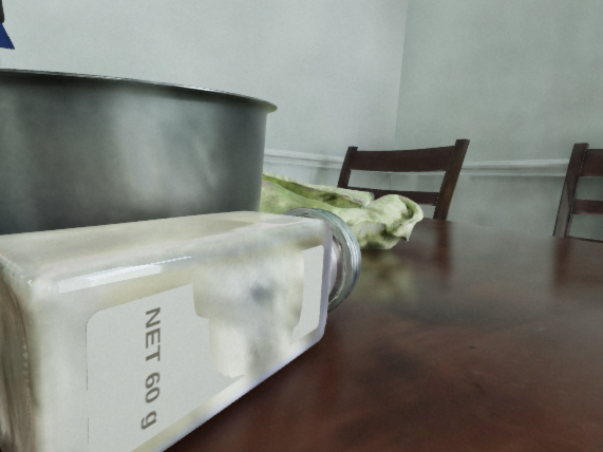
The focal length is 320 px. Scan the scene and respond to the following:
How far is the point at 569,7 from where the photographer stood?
911 millimetres

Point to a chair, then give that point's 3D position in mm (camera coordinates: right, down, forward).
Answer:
(441, 164), at (382, -169, 881)

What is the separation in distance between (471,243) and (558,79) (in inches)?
36.04

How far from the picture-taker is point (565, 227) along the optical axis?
32.01 inches

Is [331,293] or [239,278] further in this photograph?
[331,293]

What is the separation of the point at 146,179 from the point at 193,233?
0.048 meters

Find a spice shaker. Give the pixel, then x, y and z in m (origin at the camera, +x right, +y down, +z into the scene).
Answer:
(204, 317), at (-0.020, 0.019, 0.065)

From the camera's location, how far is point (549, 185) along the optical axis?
37.84 inches

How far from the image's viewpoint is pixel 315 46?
118.3 cm

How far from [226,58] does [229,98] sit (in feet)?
3.443

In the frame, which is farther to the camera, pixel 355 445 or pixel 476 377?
pixel 476 377

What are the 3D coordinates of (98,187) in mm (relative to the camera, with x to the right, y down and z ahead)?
(-66, -13, 102)

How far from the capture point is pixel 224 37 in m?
1.009

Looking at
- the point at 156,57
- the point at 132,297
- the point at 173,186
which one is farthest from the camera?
the point at 156,57

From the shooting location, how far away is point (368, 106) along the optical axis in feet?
4.442

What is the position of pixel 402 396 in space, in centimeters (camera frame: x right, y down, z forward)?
(2.7, 4.5, 8.6)

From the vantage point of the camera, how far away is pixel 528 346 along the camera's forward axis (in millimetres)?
120

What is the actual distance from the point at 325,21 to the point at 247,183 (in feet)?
4.228

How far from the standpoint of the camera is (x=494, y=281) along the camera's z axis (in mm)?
208
